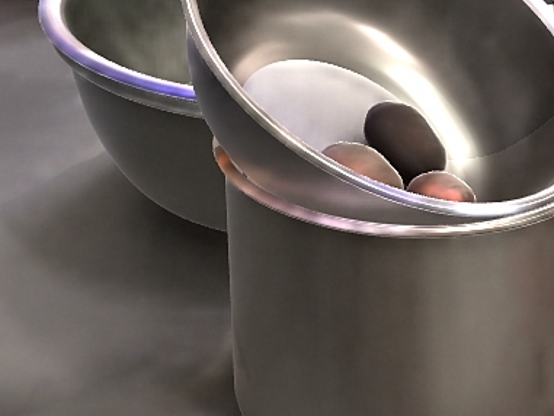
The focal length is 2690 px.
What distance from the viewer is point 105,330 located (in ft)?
3.72

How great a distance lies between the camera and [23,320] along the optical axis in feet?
3.74

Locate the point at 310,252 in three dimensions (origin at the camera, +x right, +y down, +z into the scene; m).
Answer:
(0.012, 0.016, 0.986)

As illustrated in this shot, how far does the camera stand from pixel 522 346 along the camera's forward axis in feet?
3.31

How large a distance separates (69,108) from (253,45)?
28.4cm

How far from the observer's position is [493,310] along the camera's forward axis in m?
0.99

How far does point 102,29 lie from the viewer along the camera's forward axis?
126.9 cm

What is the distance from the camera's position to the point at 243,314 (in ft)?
3.40

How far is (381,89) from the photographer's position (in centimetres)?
108.4

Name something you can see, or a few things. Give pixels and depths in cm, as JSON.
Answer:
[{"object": "tall steel pot", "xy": [368, 300], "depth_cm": 98.5}]

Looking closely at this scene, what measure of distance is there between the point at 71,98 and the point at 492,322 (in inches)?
16.03

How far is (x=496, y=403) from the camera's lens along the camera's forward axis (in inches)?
39.89

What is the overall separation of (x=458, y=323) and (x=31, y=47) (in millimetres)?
473

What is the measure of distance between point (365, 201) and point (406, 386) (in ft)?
0.26

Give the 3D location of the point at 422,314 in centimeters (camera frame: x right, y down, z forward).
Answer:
(5.3, 3.9, 98.5)
